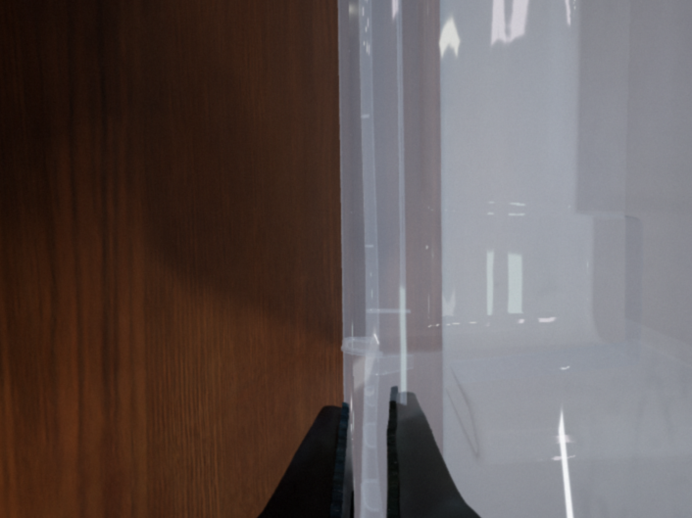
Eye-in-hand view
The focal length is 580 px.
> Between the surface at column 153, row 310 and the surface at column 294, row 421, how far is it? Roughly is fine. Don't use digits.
Twelve centimetres.
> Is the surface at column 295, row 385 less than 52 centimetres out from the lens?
Yes.
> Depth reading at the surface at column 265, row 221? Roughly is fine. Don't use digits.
Twenty-six centimetres.
